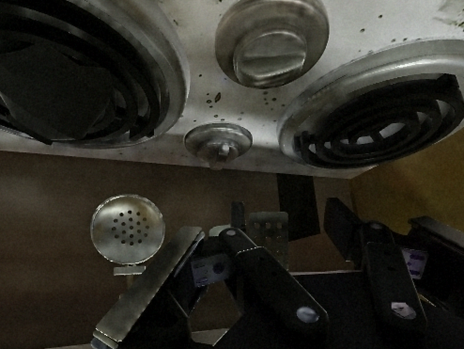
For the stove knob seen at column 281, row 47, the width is 3.3 cm.
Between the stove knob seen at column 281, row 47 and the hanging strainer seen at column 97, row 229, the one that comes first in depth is the stove knob.
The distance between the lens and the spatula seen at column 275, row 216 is 19.3 cm.
